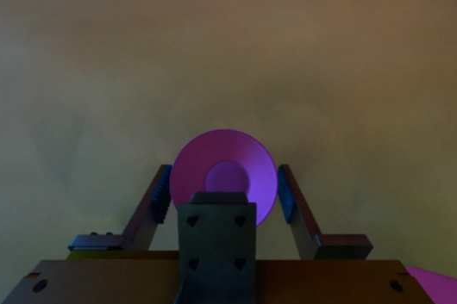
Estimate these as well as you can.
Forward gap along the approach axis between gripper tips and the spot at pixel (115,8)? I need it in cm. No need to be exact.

The spot at pixel (115,8): 19 cm.

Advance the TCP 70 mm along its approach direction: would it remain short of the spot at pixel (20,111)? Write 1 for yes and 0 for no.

1

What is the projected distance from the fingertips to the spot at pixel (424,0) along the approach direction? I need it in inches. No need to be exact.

Around 8 in forward.

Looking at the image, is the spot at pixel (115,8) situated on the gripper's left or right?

That's left.

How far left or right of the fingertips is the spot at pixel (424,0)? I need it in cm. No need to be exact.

Just about 26 cm right.

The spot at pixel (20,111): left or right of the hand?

Left, no doubt.

